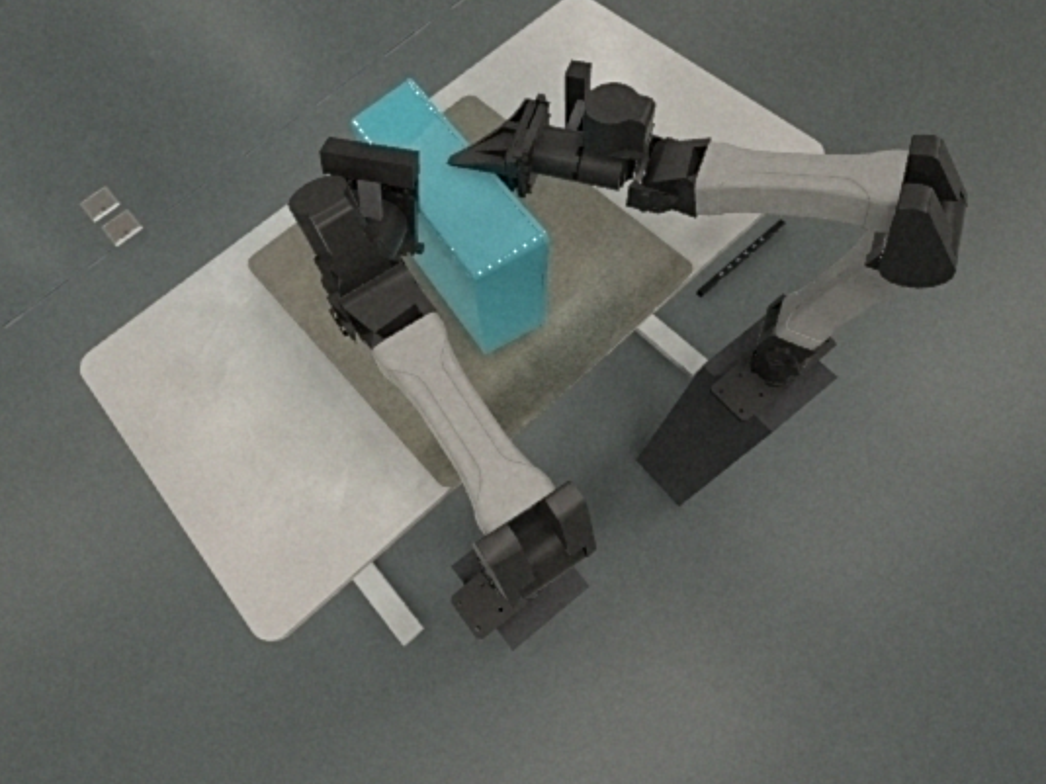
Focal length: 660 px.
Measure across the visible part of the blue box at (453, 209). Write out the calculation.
True size ≈ 37.0 cm
Opposite edges: (375, 103), (539, 326)
Size in the image = √((539 − 375)² + (326 − 103)²) = 277 px
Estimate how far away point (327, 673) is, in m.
1.473
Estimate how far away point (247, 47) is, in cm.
230.7
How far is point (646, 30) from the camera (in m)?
2.135
